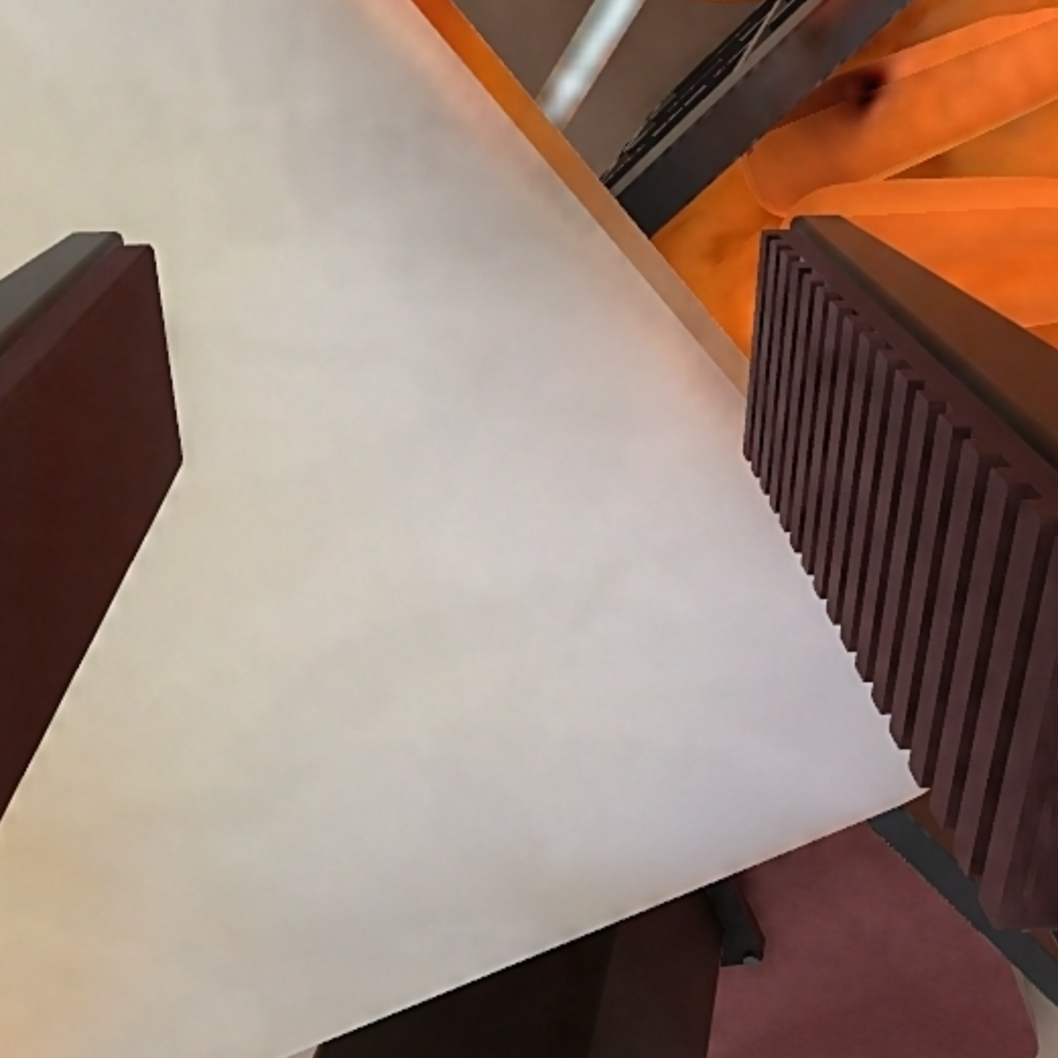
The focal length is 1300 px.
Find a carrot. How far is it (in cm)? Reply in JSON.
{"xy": [994, 86], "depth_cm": 33.2}
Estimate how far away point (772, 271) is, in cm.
11.2
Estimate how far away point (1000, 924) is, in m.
0.066
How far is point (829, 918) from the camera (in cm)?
79.9
